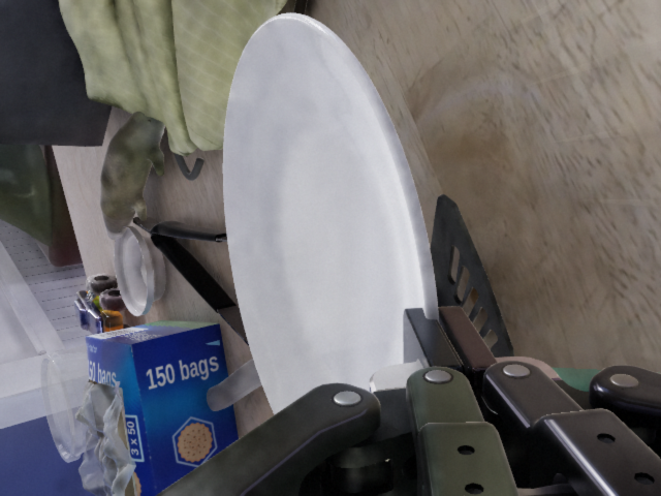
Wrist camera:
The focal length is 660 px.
I'd like to know the distance between the toy crocodile near (116,172) and the black slotted turner near (450,223). Round it. Answer: around 39 centimeters
I'd like to know the distance between the surface at (584,447) and the surface at (178,450). Round it. Answer: around 46 centimeters
I'd like to know the distance between the surface at (341,197) and the surface at (91,81). Round it. Answer: around 40 centimeters
I'd like to know the distance between the surface at (270,141) and the surface at (14,60). Round it. Answer: around 34 centimeters
how about the toy crocodile near (116,172), is it farther than 30 centimeters from the camera Answer: yes
